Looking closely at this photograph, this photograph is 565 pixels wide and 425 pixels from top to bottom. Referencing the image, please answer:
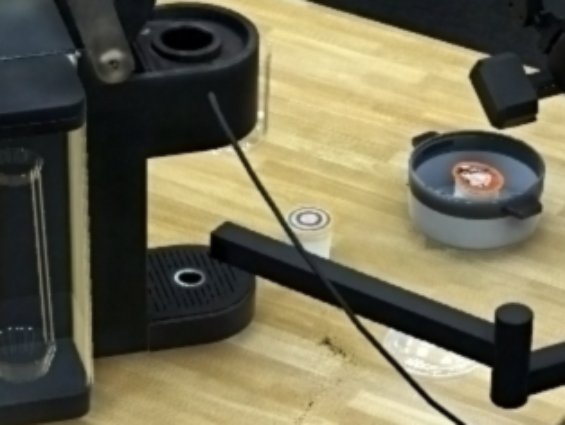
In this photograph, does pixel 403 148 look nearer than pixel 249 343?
No

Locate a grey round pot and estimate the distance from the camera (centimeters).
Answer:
(429, 191), 290.9 centimeters

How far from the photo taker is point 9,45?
2.619m

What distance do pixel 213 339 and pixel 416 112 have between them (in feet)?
1.451

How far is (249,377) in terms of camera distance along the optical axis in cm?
276.3

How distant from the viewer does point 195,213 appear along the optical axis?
298.2 cm

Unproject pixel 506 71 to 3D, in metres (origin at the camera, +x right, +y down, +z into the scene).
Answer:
(0.196, -0.123, 2.845)

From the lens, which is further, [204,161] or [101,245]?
[204,161]

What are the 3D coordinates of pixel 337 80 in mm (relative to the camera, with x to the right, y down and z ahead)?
(54, -130, 3194)

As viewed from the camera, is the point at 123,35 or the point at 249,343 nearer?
the point at 123,35

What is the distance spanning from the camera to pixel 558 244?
9.670 feet

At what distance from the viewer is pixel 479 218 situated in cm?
290.2

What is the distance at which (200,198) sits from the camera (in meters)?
3.004

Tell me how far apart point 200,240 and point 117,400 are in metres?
0.259

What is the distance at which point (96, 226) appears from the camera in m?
2.708

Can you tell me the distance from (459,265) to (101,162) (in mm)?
398

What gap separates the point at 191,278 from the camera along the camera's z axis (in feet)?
9.462

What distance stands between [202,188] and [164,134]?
34.4 centimetres
